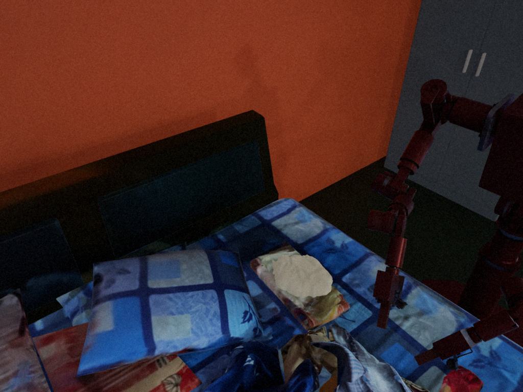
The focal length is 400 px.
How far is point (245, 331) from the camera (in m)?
1.277
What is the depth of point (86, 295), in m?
1.328
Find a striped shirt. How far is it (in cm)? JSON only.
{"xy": [357, 377], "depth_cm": 102.4}
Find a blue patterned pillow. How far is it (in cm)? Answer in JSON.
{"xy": [192, 319], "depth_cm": 121.3}
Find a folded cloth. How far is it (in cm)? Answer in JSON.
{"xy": [302, 315], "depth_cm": 129.5}
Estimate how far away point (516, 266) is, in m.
1.447
